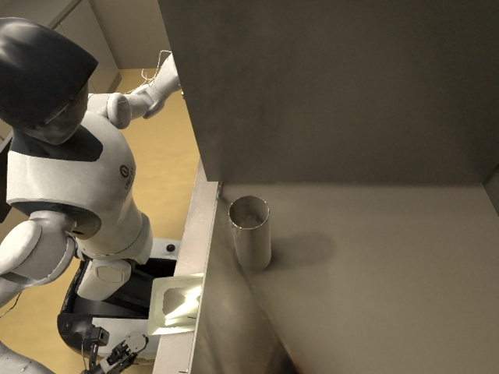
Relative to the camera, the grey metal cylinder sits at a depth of 40.7 cm.
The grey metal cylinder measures 4.6 cm across.
